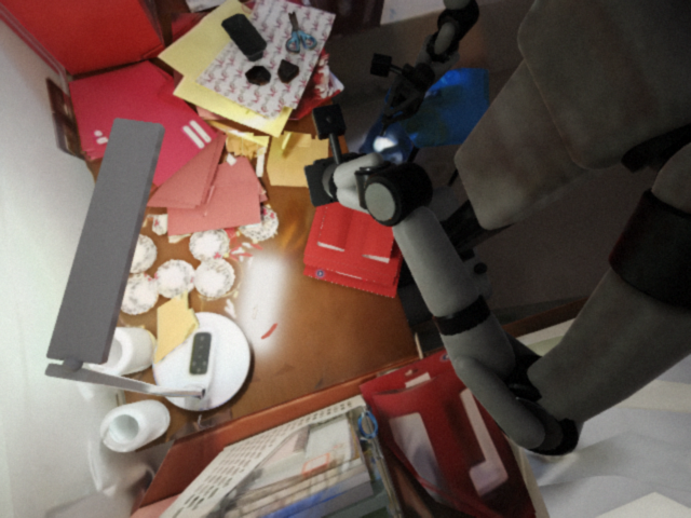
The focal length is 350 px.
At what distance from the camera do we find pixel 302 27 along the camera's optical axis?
0.757 meters

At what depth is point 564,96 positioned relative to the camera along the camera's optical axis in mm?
358

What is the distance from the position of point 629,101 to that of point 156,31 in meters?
0.868

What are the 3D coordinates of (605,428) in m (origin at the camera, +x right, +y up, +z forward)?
(0.486, -0.318, 0.652)

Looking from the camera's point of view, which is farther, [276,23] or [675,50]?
[276,23]

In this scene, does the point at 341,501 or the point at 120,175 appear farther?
the point at 341,501

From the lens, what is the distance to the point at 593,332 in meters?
0.294

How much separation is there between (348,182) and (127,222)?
267 mm

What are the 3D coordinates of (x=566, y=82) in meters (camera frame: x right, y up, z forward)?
(0.222, 0.178, 0.351)

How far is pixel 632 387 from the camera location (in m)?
0.293

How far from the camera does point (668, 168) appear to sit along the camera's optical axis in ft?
0.774

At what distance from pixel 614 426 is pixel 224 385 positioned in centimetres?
73.0

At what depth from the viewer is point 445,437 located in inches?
23.01

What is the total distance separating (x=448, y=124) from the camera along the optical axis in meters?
1.093

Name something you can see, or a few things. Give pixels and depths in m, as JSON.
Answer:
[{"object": "white plastic file tray", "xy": [176, 507], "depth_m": 0.379}, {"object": "white patterned sheet", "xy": [232, 84], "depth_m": 0.703}, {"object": "yellow sheet", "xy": [206, 40], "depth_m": 0.737}, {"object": "small black faceted block", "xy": [258, 78], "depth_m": 0.701}]

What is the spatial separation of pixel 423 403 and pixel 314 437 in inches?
7.86

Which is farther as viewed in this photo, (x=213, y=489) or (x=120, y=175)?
(x=213, y=489)

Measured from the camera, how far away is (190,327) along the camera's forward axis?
63.9cm
